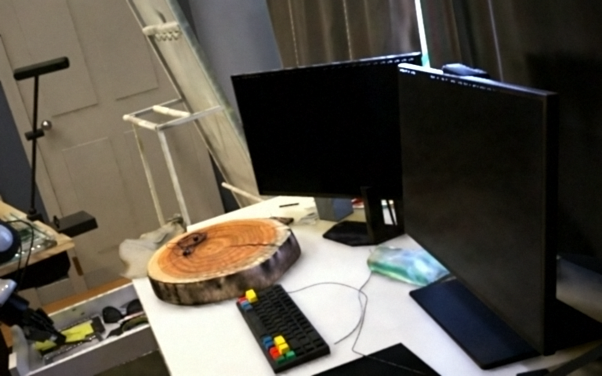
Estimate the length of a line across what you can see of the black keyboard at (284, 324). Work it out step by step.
Physical size: about 10.3 cm
Edge pixels: (256, 341), (303, 314)
Size in pixels = sqrt((303 - 256)^2 + (341 - 314)^2) = 54 px
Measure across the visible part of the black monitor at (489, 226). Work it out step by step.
Physical size: about 46.7 cm
Edge pixels: (459, 64), (515, 362)
Size in pixels = sqrt((515 - 459)^2 + (362 - 64)^2) = 303 px
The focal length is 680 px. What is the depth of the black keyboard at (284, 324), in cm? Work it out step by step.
Distance from the camera = focal length * physical size / size in pixels = 680 * 10.3 / 54 = 129.7 cm
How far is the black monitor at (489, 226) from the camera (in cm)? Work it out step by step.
Distance from the camera = focal length * physical size / size in pixels = 680 * 46.7 / 303 = 104.8 cm
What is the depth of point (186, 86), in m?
2.625
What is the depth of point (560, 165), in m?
1.112
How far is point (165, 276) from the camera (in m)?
1.518
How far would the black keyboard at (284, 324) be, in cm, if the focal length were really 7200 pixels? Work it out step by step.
Distance from the camera = focal length * physical size / size in pixels = 7200 * 10.3 / 54 = 1373.3 cm
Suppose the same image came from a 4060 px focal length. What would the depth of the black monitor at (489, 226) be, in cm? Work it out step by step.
Distance from the camera = focal length * physical size / size in pixels = 4060 * 46.7 / 303 = 625.7 cm
